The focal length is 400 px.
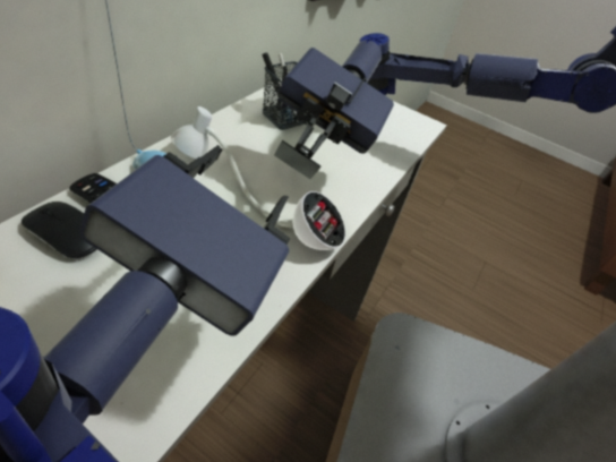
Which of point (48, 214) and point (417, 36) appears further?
point (417, 36)

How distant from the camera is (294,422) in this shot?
1139 millimetres

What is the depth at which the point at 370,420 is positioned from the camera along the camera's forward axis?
85.7 cm

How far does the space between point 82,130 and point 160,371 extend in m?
0.407

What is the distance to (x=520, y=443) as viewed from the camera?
0.661 meters

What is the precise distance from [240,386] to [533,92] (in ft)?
3.396

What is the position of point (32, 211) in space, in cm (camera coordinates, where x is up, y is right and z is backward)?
(2.7, -36.6, -54.5)

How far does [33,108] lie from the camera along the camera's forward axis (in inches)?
21.67

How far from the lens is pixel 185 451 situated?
1060 millimetres

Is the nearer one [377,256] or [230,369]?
[230,369]

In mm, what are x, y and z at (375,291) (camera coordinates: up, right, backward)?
(-221, 248, -1479)

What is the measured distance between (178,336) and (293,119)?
47.3cm

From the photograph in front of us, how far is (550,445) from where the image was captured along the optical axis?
60.3 cm

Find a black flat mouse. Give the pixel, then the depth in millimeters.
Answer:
(63,236), 514 millimeters

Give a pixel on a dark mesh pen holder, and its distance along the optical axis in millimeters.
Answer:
(270,113), 808 millimeters

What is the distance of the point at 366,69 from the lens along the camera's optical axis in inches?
23.67

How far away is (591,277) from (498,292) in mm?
421

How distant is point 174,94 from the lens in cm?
74.8

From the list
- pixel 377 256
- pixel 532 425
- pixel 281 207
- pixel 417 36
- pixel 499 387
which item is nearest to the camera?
pixel 281 207
